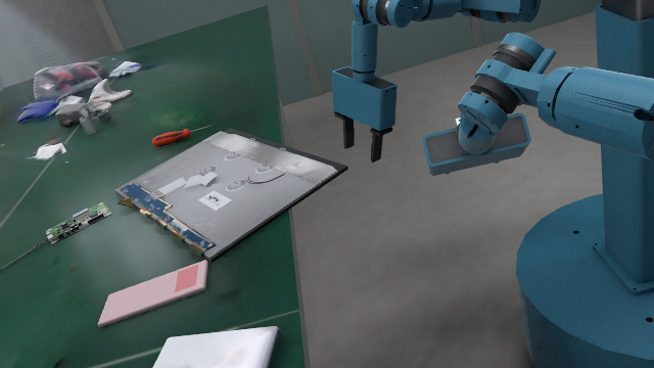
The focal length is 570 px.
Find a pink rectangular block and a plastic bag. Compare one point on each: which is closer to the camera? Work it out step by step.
Pink rectangular block: pixel (151, 290), depth ≈ 80.3 cm
Plastic bag: pixel (47, 81), depth ≈ 204.2 cm
Compare the depths: 80.3 < 204.2
Closer: pink rectangular block
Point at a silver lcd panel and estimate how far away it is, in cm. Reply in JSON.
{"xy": [237, 175], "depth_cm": 104.8}
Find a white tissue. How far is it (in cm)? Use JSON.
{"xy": [50, 151], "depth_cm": 148.3}
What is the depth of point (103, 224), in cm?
104.7
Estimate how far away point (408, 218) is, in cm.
212.1
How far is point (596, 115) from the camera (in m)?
0.514
